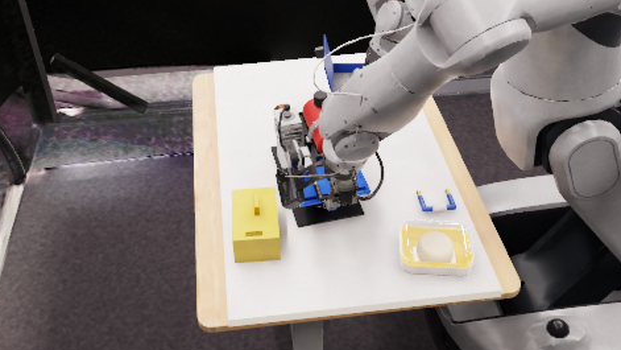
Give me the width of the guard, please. around 0.09 m
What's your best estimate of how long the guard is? around 0.15 m
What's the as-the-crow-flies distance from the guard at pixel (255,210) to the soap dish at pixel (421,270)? around 0.33 m
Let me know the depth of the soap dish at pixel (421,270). around 1.28 m
